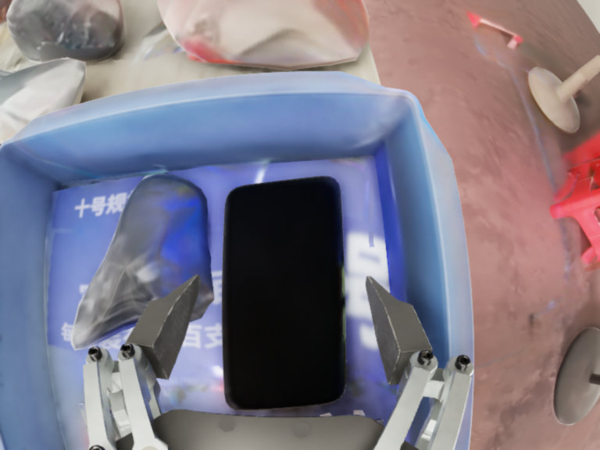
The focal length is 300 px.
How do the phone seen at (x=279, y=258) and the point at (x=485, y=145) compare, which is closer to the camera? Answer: The phone seen at (x=279, y=258)
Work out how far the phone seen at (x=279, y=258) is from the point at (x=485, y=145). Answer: About 1.096 metres
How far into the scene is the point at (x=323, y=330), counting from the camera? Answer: About 0.176 metres
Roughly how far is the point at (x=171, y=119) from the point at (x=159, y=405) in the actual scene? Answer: About 0.136 metres
